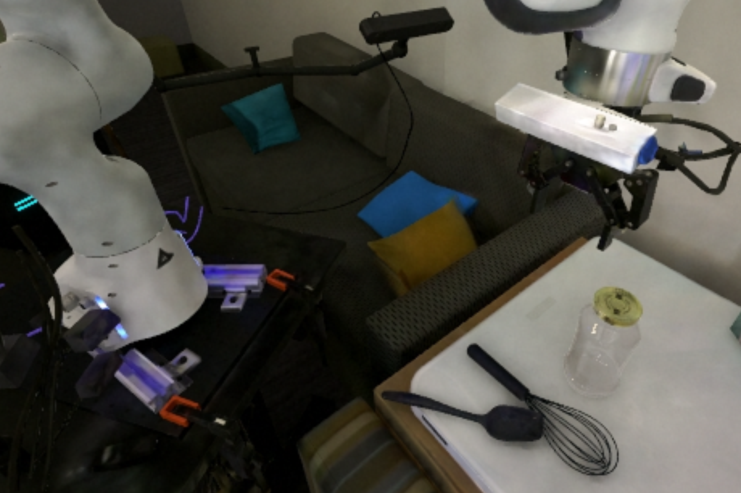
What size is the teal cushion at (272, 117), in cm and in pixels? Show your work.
Physical size ≈ 22.1 cm
Opposite edges: (238, 129), (291, 111)
Apparent size = √((291 − 238)² + (129 − 111)²) = 56 px
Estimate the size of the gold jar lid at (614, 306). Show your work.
Physical size ≈ 6.9 cm
Opposite edges: (593, 306), (642, 306)
Apparent size = 642 − 593 = 49 px
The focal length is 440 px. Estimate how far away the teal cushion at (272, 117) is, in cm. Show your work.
Distance = focal length × physical size ÷ apparent size = 440 × 22.1 ÷ 56 = 173.6 cm
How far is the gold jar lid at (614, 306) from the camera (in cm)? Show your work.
Distance = focal length × physical size ÷ apparent size = 440 × 6.9 ÷ 49 = 62.0 cm
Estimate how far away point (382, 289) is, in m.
1.17
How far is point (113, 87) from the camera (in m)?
0.49
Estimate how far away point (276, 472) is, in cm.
101.0
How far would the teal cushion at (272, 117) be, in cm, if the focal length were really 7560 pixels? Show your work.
Distance = focal length × physical size ÷ apparent size = 7560 × 22.1 ÷ 56 = 2983.5 cm
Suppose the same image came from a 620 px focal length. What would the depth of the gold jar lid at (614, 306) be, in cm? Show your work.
Distance = focal length × physical size ÷ apparent size = 620 × 6.9 ÷ 49 = 87.3 cm
